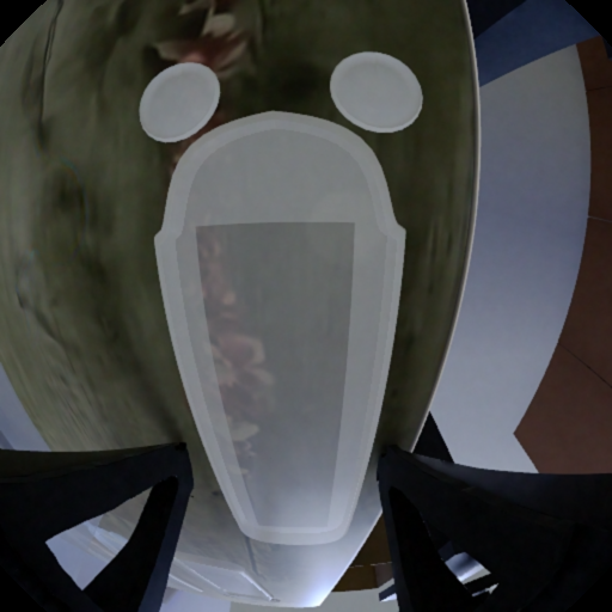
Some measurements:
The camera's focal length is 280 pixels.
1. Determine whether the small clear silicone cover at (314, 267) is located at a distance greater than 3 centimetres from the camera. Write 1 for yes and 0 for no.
1
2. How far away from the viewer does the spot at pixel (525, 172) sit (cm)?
66.4 centimetres
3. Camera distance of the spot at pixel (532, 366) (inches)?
37.9 inches
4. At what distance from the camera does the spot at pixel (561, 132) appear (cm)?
57.9 centimetres
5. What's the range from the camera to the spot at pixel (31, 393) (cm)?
7.2 centimetres
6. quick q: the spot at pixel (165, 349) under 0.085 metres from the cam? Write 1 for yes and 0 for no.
1
